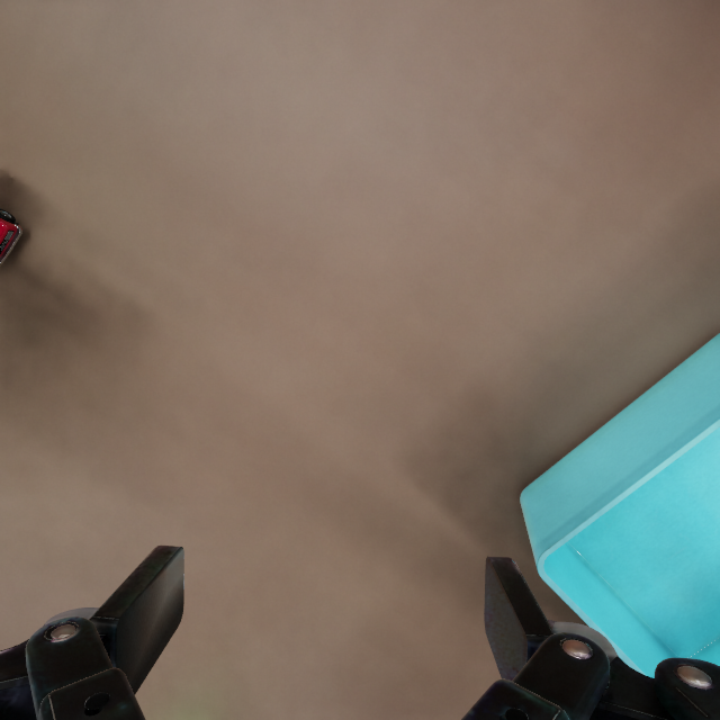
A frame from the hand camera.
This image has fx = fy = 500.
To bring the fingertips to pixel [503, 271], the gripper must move 12 cm right, 11 cm up and 26 cm forward.
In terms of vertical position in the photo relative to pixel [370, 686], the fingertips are further up.
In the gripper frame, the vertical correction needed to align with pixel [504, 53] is 27 cm up.
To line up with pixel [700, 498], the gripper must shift right.
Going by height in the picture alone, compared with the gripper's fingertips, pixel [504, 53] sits higher.
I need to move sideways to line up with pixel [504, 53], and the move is 11 cm right.
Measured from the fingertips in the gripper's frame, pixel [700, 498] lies 29 cm right, 8 cm down and 27 cm forward.
